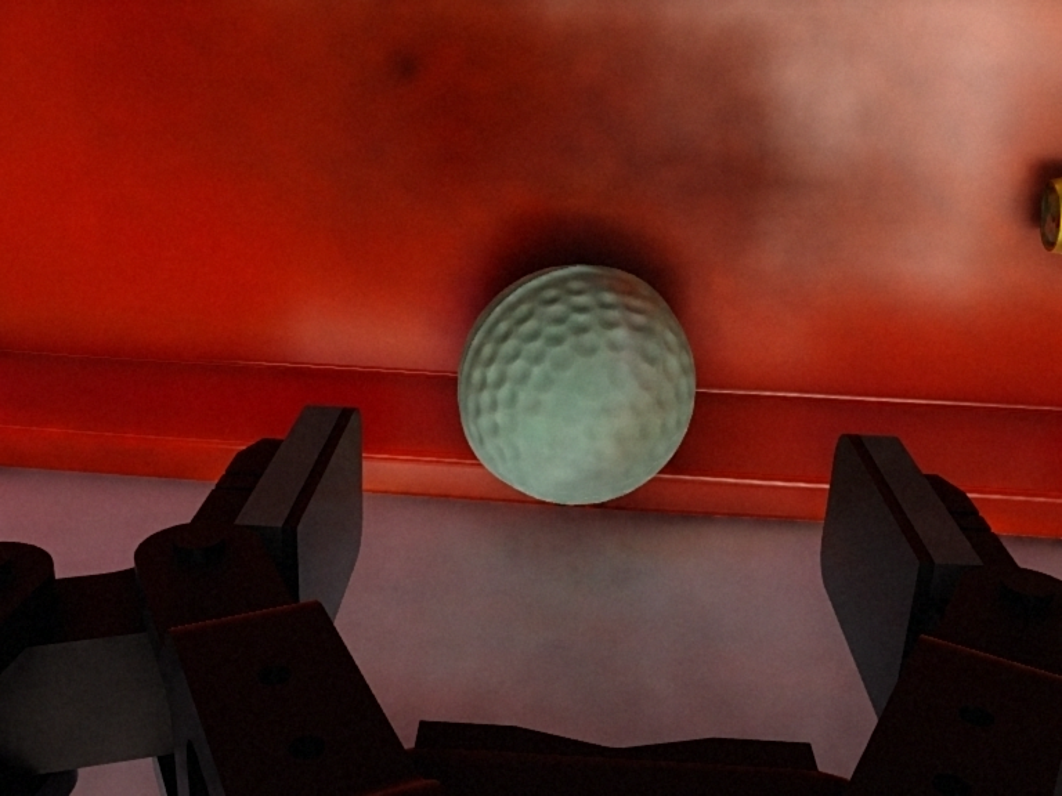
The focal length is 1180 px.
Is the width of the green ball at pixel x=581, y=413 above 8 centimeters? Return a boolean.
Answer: False
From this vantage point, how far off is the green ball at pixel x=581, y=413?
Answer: The depth is 7.1 inches.
